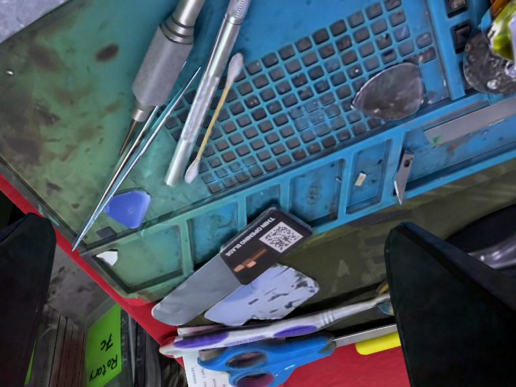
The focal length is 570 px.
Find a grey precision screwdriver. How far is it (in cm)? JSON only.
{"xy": [149, 87], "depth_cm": 24.3}
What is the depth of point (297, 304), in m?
0.38
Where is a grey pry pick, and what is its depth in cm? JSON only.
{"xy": [400, 89], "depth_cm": 26.4}
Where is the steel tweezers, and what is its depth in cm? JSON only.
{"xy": [111, 185], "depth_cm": 28.7}
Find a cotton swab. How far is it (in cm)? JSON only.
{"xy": [234, 68], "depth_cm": 24.8}
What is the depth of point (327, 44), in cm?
25.0
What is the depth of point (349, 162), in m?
0.29
